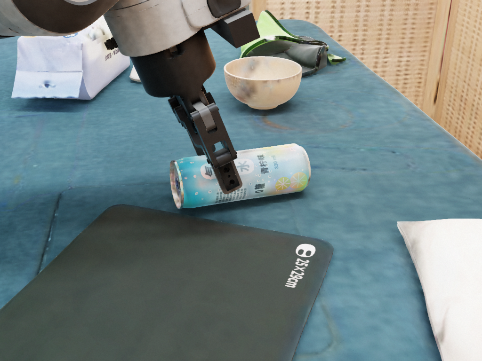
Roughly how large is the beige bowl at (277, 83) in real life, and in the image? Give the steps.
Actual size: about 11.0 cm
Edge pixels: (225, 82), (300, 82)
Size in pixels = 300 - 225 = 75 px
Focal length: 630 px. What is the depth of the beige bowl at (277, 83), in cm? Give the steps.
Depth = focal length * actual size / size in pixels = 630 * 11.0 / 75 = 92.4 cm
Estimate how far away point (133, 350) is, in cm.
48.5
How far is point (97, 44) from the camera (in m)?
0.984
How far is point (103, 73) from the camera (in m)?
1.013
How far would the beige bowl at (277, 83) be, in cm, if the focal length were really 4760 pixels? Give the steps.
Depth = focal length * actual size / size in pixels = 4760 * 11.0 / 75 = 698.1 cm
